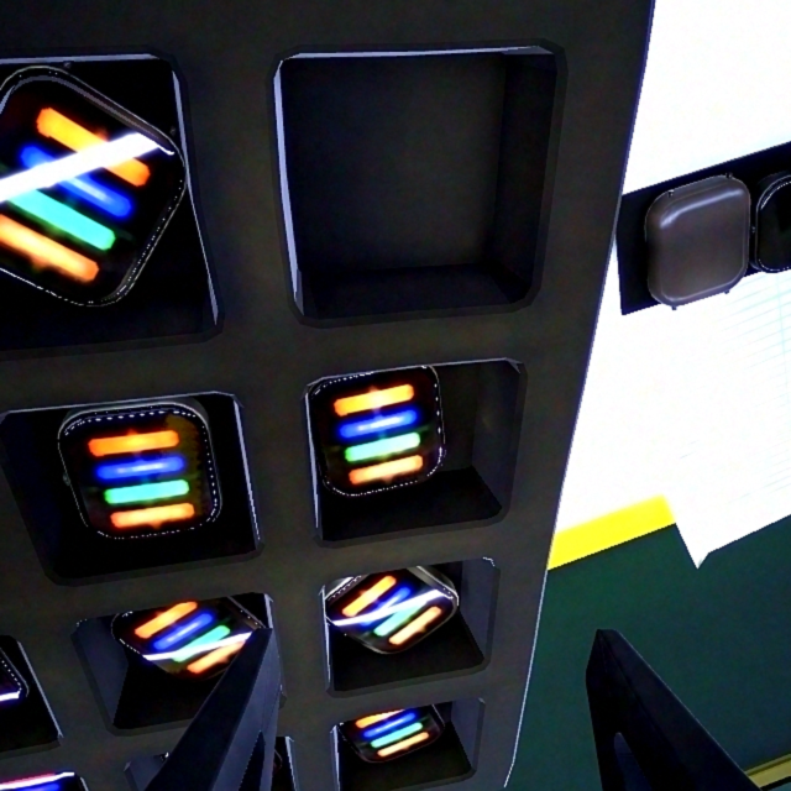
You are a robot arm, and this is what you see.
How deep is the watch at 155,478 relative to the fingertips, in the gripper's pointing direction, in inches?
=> 3 inches
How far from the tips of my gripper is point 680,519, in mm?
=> 295 millimetres
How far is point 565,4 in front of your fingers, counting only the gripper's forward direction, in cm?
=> 9 centimetres
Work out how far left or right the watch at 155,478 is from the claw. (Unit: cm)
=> 8 centimetres to the left
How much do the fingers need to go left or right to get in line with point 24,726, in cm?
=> 14 centimetres to the left
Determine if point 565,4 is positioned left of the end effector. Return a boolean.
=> false
